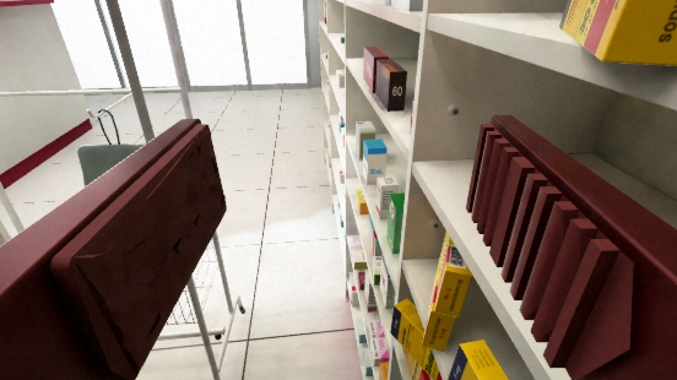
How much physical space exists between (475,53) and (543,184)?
0.339 metres

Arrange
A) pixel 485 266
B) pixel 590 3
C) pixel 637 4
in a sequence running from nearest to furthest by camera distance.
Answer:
pixel 637 4 < pixel 590 3 < pixel 485 266

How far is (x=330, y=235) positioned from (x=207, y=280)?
0.593m

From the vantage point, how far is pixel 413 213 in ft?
1.418

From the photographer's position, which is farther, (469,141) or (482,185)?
(469,141)

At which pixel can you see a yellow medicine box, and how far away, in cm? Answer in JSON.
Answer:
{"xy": [440, 324], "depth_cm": 33.0}

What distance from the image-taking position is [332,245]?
1.715 metres

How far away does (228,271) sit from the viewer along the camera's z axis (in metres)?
1.571

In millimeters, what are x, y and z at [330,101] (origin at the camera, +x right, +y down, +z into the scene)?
(-33, -405, 1661)

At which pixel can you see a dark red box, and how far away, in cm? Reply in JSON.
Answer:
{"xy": [369, 61], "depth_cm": 65.6}

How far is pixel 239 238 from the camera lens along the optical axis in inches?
70.03

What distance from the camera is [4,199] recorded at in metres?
0.949

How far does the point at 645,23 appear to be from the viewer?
104mm

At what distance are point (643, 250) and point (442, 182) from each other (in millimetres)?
328

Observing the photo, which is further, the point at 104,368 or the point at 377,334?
the point at 377,334

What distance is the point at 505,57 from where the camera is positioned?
0.351 meters

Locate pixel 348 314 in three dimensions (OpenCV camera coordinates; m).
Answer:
(0.042, 0.473, 1.349)

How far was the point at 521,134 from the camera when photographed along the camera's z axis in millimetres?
63

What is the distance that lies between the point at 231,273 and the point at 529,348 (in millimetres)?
1504
